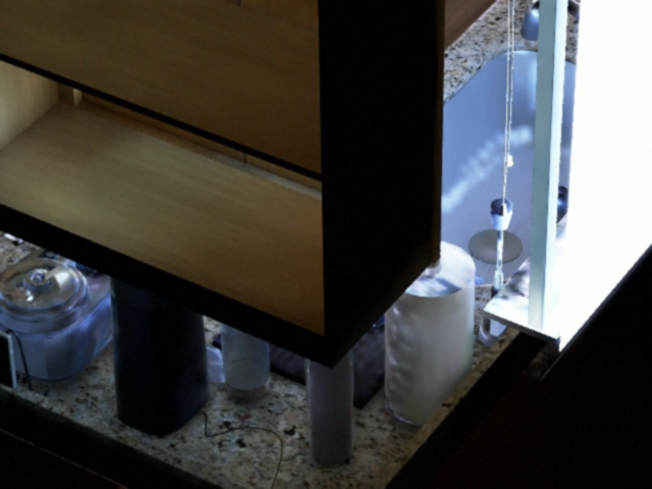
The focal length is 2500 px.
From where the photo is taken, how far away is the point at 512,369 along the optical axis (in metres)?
4.404

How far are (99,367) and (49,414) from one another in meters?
0.248

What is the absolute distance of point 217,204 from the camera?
401.1cm

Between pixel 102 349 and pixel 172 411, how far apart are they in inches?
9.27

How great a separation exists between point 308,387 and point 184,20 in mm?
710

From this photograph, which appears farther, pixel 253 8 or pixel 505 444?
pixel 505 444

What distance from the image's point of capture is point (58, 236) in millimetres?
3954

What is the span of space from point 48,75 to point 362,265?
55.0cm

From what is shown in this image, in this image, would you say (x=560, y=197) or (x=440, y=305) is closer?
(x=440, y=305)

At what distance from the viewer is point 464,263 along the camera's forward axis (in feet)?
13.820

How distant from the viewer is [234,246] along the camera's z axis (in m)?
3.928

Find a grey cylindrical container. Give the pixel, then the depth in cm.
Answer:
(324, 417), 419.9 cm

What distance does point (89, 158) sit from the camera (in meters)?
4.110

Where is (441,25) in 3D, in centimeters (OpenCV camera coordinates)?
(17.0, -32.1, 367.2)

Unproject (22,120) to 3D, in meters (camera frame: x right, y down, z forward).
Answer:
(-0.504, -0.206, 4.161)

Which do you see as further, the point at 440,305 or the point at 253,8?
the point at 440,305

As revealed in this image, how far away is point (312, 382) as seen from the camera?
4.167 meters

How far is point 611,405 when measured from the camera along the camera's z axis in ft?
18.189
